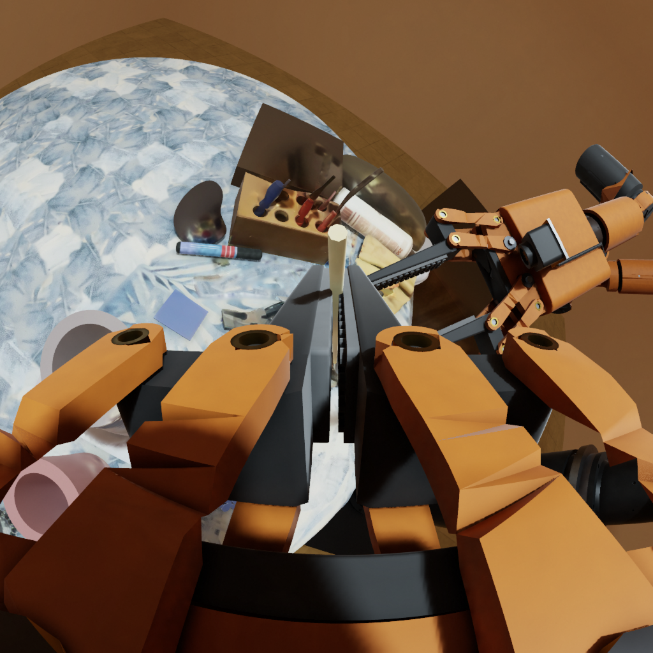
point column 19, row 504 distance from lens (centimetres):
14.5
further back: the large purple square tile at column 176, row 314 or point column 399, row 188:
point column 399, row 188
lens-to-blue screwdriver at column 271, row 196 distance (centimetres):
44.2
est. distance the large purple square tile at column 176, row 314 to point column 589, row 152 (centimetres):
56.8
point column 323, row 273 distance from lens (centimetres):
9.8
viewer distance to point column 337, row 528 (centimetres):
74.5
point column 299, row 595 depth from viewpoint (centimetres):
1.5
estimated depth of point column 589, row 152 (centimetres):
23.2
